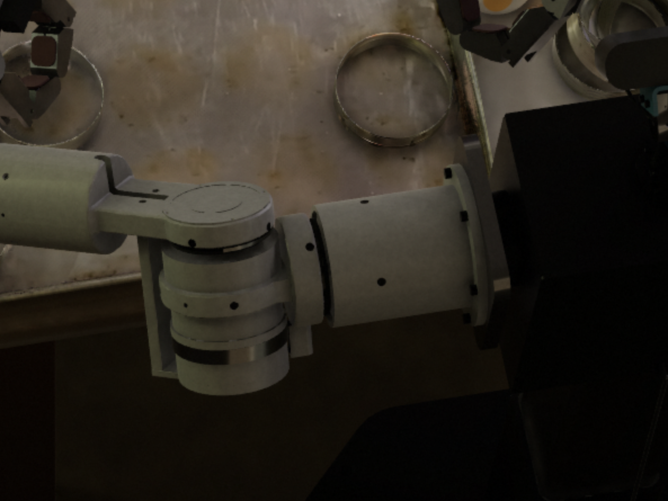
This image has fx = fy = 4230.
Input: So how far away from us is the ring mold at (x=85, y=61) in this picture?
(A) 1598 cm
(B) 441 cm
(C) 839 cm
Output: (B)
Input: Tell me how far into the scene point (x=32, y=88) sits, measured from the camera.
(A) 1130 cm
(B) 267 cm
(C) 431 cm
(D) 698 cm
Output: (C)
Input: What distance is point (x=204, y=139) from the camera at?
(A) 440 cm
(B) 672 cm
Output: (A)
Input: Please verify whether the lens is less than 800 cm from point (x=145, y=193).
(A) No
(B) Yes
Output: (B)
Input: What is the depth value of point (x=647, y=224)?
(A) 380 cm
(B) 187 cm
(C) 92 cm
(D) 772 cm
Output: (A)
